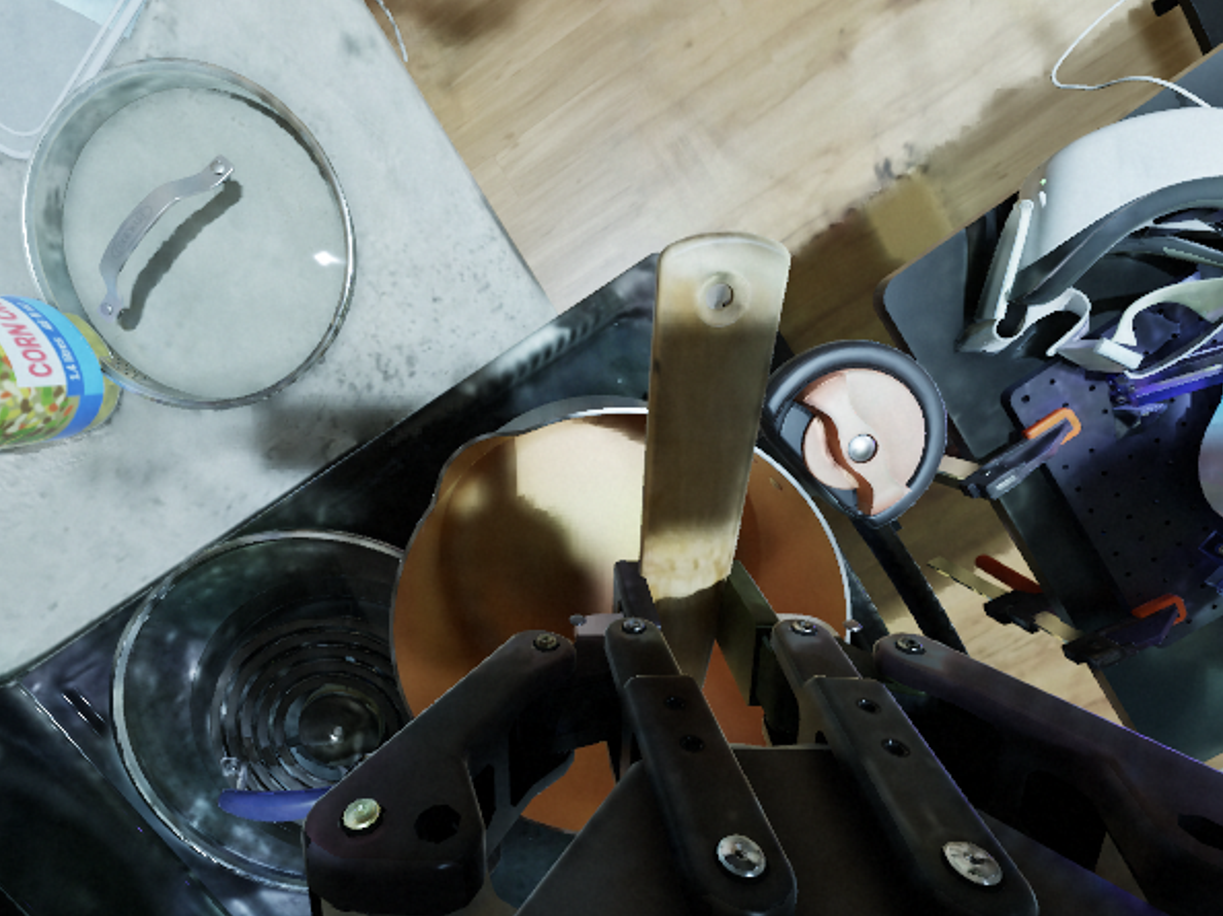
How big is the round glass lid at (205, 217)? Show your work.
Real size: about 21.4 cm
Edges: (74, 327), (310, 131)
Size in pixels = sqrt((310 - 74)^2 + (327 - 131)^2) = 307 px
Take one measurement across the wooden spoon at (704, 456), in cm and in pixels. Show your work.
Real size: about 2.6 cm
Edges: (644, 445), (751, 465)
Size in pixels = sqrt((751 - 644)^2 + (465 - 445)^2) = 109 px
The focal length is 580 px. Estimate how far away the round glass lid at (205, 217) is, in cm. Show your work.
Distance = focal length * real size / size in pixels = 580 * 21.4 / 307 = 40.4 cm
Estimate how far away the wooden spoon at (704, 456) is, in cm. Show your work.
Distance = focal length * real size / size in pixels = 580 * 2.6 / 109 = 13.8 cm
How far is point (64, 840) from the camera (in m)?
0.415
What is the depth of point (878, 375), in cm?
24.4
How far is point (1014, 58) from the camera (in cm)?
115.0
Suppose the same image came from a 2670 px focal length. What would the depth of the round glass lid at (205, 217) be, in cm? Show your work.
Distance = focal length * real size / size in pixels = 2670 * 21.4 / 307 = 186.1 cm
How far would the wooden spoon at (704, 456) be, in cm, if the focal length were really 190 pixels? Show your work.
Distance = focal length * real size / size in pixels = 190 * 2.6 / 109 = 4.5 cm
